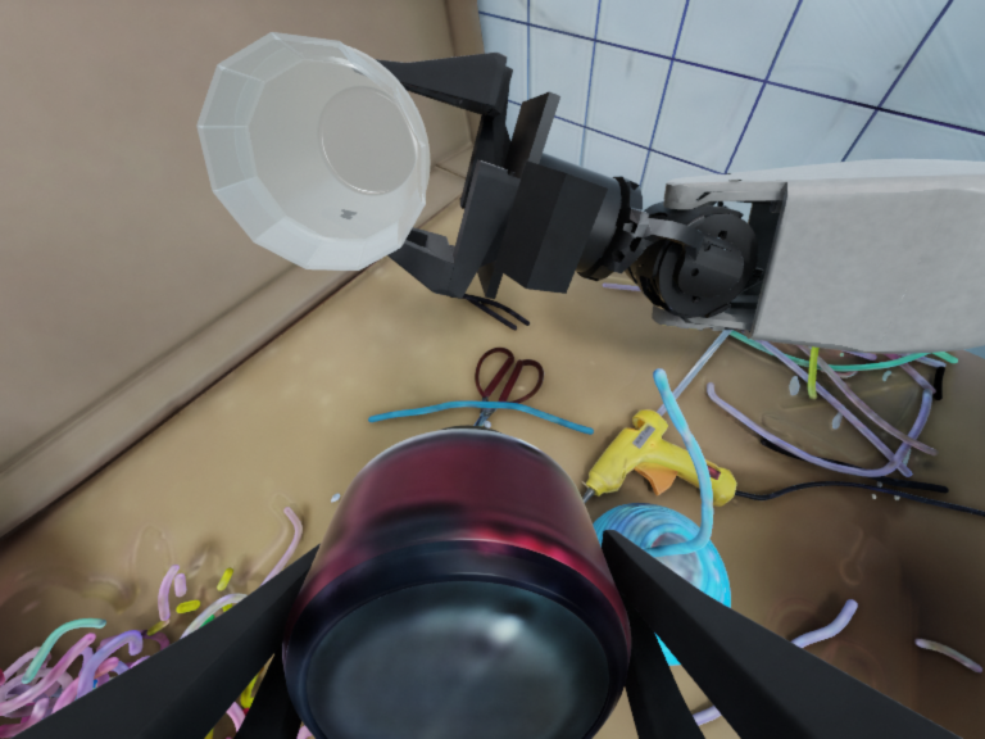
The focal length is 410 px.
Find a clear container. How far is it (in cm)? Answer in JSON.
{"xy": [339, 137], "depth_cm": 14.4}
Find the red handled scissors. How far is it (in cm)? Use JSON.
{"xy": [493, 382], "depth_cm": 44.8}
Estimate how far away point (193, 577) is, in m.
0.374
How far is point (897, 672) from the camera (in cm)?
30.5
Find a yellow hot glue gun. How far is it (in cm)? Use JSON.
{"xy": [643, 447], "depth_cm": 38.3}
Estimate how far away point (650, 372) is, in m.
0.454
